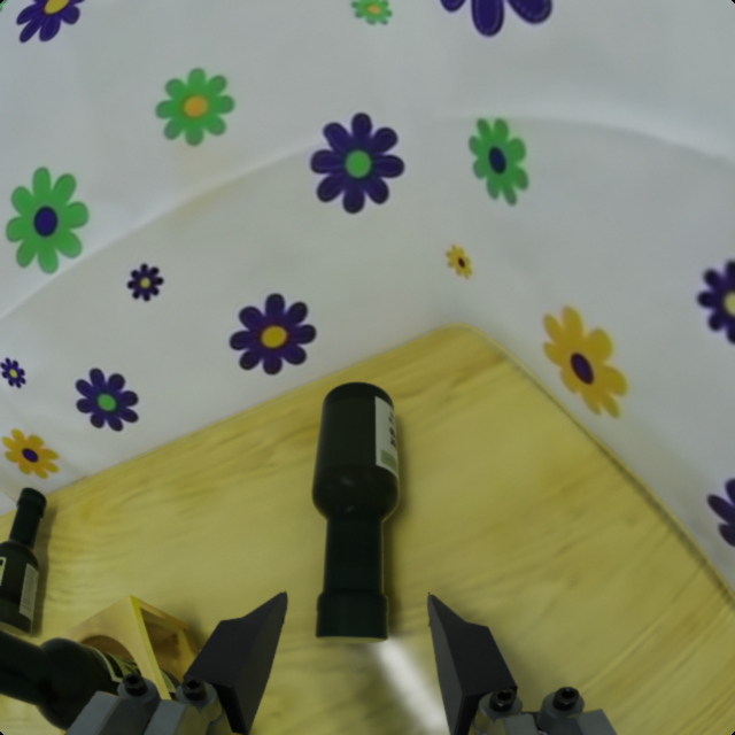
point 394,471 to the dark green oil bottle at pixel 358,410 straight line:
4.0 cm
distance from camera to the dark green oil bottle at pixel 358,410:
19.7 cm
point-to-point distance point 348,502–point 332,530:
1.6 cm
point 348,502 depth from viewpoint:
16.1 cm
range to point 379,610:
12.5 cm
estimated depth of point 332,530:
15.6 cm
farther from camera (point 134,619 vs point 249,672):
point 134,619
